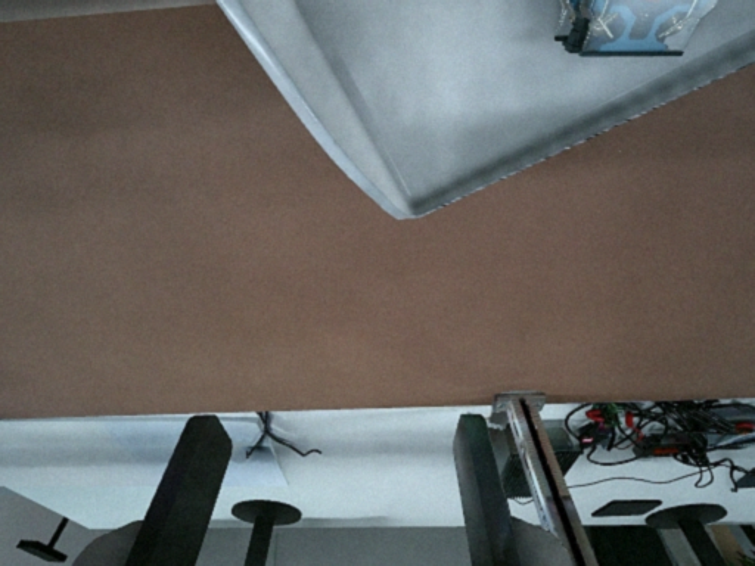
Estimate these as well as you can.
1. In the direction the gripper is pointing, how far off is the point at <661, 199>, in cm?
Approx. 25.7 cm.
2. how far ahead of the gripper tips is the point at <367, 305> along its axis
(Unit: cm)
26.3 cm or so.
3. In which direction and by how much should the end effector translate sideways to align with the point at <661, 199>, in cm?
About 29.7 cm to the right, I think.
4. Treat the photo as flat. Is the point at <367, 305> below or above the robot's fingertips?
The point at <367, 305> appears above the robot's fingertips in the photo.
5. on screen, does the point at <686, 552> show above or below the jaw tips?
In the picture, the point at <686, 552> is below the jaw tips.
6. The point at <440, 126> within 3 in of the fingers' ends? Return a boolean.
False
